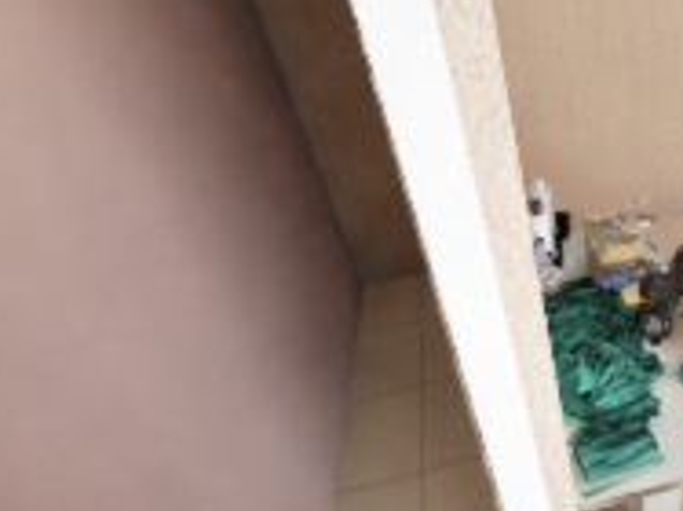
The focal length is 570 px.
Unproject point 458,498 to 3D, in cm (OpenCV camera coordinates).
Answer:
(47.1, 91.9, 212.7)

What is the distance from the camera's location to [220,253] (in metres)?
2.032

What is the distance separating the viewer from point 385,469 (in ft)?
7.885

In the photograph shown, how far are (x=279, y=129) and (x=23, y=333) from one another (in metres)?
1.802

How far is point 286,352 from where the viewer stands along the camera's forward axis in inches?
91.23

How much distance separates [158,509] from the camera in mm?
1451

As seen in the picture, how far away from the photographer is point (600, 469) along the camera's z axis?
45.03 inches

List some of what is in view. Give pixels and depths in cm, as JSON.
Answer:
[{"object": "cream overlock sewing machine", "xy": [622, 246], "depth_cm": 157.5}]

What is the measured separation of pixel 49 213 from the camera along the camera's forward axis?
4.596 ft

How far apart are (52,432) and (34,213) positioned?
40.7 centimetres

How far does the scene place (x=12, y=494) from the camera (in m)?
1.153

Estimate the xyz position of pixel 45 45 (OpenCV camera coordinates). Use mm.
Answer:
(-535, -439, 1531)

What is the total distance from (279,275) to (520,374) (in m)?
1.635

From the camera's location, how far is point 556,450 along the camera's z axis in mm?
952
